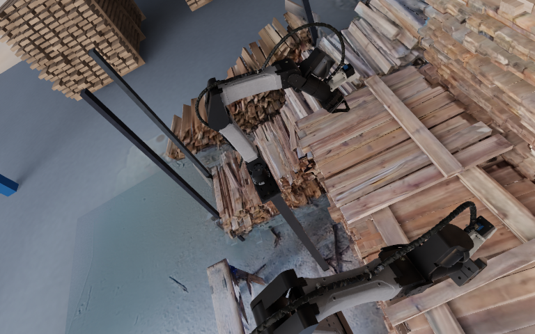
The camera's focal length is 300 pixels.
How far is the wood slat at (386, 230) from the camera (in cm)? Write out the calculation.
True span ~ 6.1 cm
Edge pixels: (380, 234), (398, 223)
Apparent span = sqrt((398 - 380)**2 + (234 - 223)**2) = 21 px
Distance from the camera = focal length * true span / apparent span = 300 * 6.1 / 21 = 87.1 cm
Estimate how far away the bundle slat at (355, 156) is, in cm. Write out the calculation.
True span ~ 31.5 cm
Edge pixels: (322, 173), (406, 132)
Apparent span = sqrt((406 - 322)**2 + (173 - 132)**2) = 93 px
Distance from the camera = focal length * true span / apparent span = 300 * 31.5 / 93 = 101.6 cm
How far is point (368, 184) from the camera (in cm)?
95.2
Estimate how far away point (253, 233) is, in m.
2.247
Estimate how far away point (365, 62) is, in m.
1.623
